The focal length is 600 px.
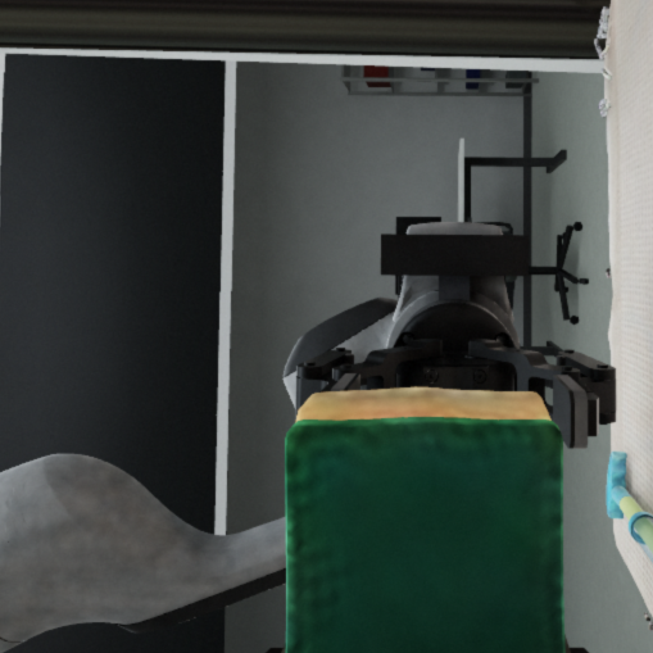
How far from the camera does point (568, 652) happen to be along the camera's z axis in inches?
5.98

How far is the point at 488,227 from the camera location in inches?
14.87

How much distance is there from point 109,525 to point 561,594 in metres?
0.373

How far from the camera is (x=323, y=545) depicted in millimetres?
154

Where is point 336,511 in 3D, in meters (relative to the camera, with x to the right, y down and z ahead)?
(0.004, 0.042, 0.152)

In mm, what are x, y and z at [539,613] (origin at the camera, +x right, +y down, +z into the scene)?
(51, 66, 144)

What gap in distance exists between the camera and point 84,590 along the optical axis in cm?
45.2

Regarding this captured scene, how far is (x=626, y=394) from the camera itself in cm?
69.5

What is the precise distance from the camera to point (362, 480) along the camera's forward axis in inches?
5.90

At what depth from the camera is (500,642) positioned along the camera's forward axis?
0.483 feet

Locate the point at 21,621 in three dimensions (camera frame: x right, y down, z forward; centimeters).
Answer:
(-18.0, 17.6, 45.3)

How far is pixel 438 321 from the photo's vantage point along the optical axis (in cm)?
33.9

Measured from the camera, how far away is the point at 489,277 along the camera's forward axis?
0.379 m
